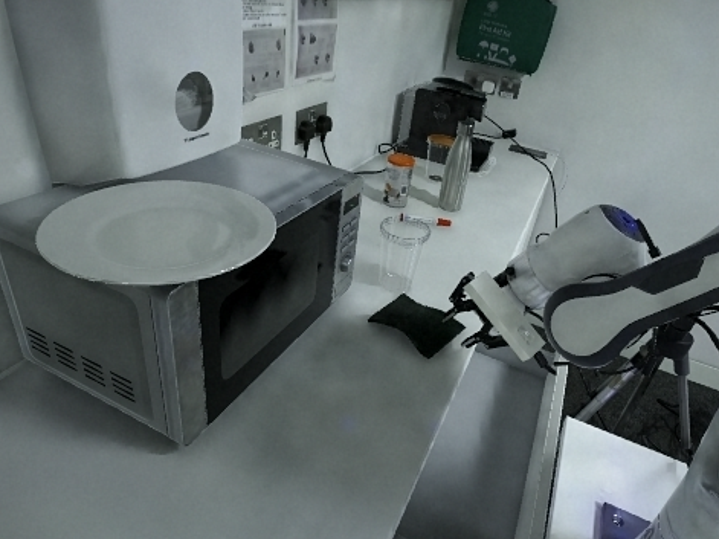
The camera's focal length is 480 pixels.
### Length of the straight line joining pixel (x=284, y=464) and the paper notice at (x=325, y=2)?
About 0.987 m

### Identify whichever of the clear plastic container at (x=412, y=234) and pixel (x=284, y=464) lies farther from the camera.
The clear plastic container at (x=412, y=234)

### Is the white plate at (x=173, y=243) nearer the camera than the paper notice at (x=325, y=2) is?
Yes

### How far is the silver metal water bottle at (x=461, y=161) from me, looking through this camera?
About 1.259 m

